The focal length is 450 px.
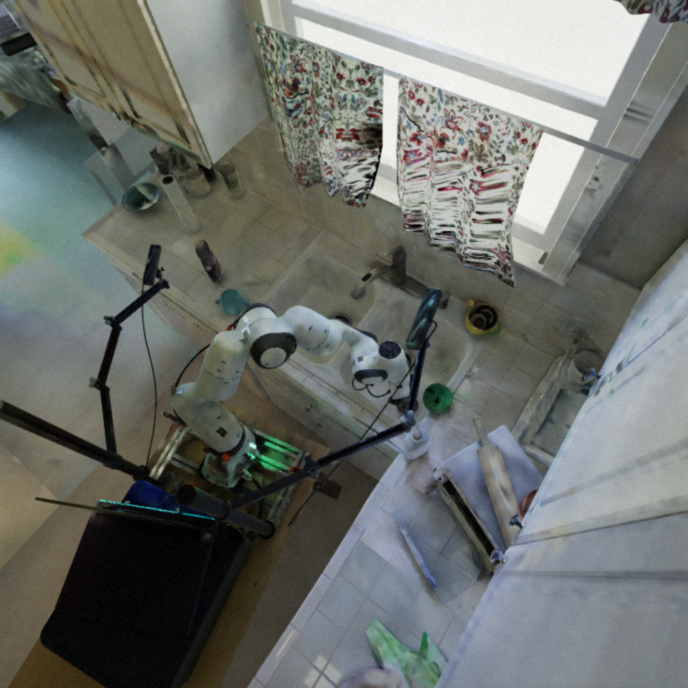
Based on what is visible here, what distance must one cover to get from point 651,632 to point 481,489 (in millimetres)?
927

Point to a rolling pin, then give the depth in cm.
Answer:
(498, 490), 116.6 cm

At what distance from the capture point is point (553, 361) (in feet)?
5.221

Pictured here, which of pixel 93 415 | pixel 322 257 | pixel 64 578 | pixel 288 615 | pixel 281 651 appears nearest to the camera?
pixel 281 651

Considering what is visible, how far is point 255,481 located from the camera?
1.546m

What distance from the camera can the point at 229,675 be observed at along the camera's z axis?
1999 millimetres

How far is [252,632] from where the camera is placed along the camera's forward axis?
206.9 cm

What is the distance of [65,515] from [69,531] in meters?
0.090

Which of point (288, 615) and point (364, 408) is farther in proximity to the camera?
point (288, 615)

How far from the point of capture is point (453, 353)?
5.942 feet

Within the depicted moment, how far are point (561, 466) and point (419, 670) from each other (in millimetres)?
740

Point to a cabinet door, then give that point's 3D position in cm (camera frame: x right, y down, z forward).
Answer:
[163,119], at (-56.2, -69.9, 139.6)

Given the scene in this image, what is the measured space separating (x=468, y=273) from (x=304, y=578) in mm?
1617

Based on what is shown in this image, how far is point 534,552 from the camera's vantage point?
710mm

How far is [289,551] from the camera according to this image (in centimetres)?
221.2

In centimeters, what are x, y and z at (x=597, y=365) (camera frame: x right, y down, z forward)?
(83.0, 7.2, 146.5)

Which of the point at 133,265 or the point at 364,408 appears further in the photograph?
the point at 133,265

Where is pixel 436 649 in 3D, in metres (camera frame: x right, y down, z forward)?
(0.254, 0.837, 1.227)

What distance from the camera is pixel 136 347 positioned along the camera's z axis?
2806 mm

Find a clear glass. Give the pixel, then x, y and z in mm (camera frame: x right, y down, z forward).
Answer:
(234, 188), at (-493, -698, 2014)

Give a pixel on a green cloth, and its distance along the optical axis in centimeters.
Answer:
[397, 663], 121.0 centimeters
